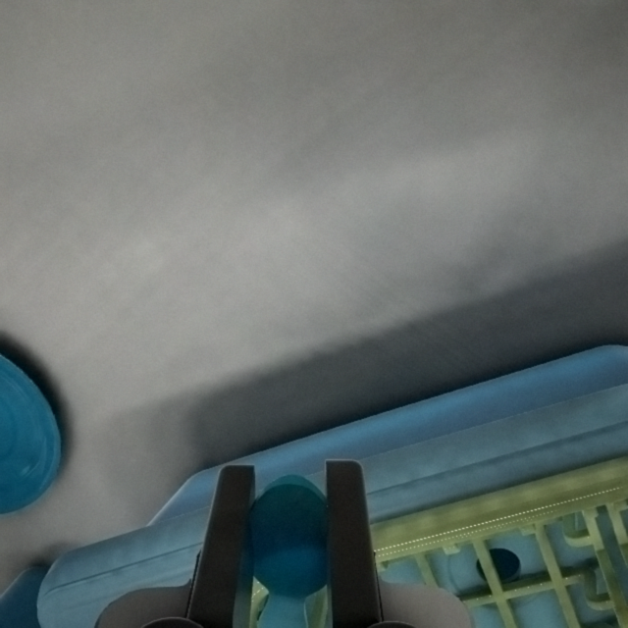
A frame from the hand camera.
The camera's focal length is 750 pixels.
If I'm looking through this camera, how far away is the yellow-green drying rack at pixel 415,539? Round it. Reply in plain English.
The photo places the yellow-green drying rack at pixel 415,539 at a depth of 23 cm.
How far back from the lens is the blue toy sink at pixel 453,478? Round it. Reply in plain English.
The blue toy sink at pixel 453,478 appears at a camera distance of 23 cm.
Estimate depth: the point at 386,416. Round it. Reply in plain English.
Looking through the camera, the point at 386,416 is about 33 cm away.
Quick one: depth of the point at 595,463? Round it. Reply in plain English.
From where the picture was taken, the point at 595,463 is about 22 cm away.
How far from the camera would you say the point at 422,366 is? Round it. Reply in plain English.
The depth of the point at 422,366 is 33 cm.
